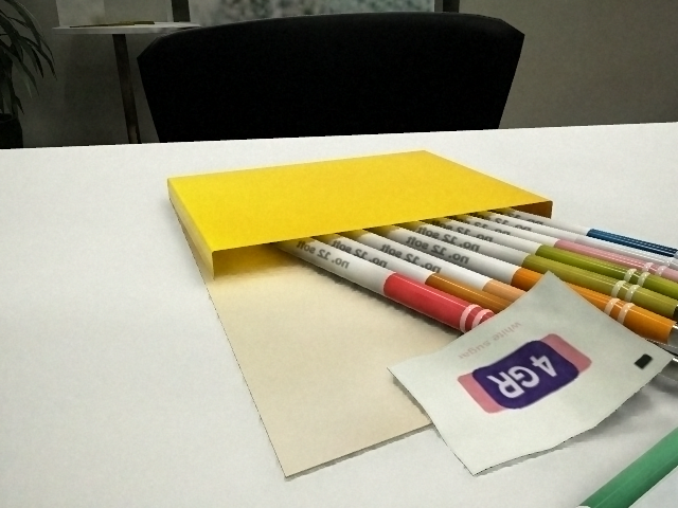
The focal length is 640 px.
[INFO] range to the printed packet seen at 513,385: 5 inches
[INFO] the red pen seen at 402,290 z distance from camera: 6 inches
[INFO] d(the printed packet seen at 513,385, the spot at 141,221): 6 inches
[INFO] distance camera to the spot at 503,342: 5 inches
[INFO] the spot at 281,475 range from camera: 4 inches
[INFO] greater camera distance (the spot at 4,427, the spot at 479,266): the spot at 479,266
